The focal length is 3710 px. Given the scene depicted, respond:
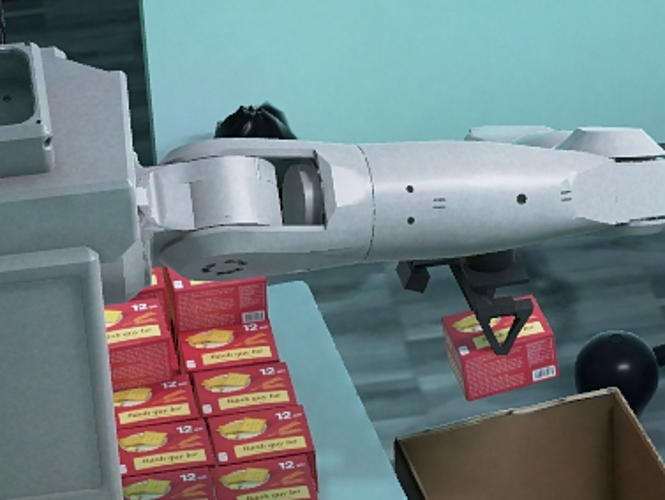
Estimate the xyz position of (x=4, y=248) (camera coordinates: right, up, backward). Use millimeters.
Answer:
(-286, 1, -3239)

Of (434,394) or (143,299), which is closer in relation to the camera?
(143,299)

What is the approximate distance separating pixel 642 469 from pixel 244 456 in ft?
1.731

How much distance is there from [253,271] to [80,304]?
303 millimetres

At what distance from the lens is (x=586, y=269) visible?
6.167 m

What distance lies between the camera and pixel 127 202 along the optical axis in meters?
3.232

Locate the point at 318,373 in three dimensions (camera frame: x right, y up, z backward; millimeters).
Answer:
(-17, -149, -4482)

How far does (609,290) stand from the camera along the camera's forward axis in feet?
20.044

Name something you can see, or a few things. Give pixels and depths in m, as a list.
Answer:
- biscuit box (498, 377): 4.204 m

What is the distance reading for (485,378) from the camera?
420.2 cm

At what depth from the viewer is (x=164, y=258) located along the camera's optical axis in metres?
3.502

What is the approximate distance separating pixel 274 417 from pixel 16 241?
3.299ft

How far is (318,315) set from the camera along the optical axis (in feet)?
15.063

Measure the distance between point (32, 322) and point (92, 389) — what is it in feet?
0.296

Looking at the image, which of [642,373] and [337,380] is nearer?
[337,380]

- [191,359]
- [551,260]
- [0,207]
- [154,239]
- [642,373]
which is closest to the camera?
[0,207]

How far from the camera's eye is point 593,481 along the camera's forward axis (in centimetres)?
450.4

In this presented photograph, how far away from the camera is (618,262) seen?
6181 mm
